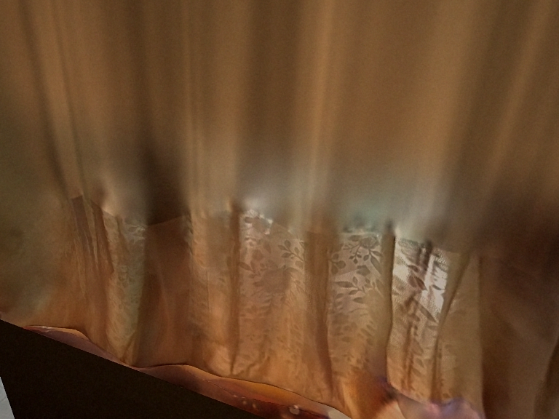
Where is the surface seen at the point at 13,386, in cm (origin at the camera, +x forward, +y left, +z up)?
(142.3, 94.6, -63.0)

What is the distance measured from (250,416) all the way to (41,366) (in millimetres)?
751

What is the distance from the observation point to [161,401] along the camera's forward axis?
114.1 cm

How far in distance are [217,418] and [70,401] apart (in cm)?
57.6

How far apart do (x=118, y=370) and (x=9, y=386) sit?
59.6cm

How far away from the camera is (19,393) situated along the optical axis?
142.8 centimetres

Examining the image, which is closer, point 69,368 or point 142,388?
point 142,388

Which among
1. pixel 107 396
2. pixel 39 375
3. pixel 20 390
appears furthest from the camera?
pixel 20 390

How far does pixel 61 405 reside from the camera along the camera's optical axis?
4.450 feet

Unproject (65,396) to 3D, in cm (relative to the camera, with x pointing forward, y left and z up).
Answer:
(132.2, 70.8, -61.7)

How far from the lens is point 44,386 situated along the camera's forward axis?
1346 millimetres

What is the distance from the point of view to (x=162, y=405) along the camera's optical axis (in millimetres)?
1148

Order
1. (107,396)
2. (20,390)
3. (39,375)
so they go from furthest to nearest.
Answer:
(20,390) > (39,375) > (107,396)

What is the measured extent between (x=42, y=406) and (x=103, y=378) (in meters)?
0.42

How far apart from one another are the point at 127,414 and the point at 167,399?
0.21 meters

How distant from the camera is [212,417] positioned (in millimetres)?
1090

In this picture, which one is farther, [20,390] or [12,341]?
[20,390]

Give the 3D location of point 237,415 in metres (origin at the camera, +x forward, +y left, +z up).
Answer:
(1.048, 0.110, -0.540)

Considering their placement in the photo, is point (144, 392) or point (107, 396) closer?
point (144, 392)

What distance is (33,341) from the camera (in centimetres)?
125.3

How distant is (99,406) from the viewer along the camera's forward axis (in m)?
1.27

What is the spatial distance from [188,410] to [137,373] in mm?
177

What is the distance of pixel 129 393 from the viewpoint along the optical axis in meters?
1.18
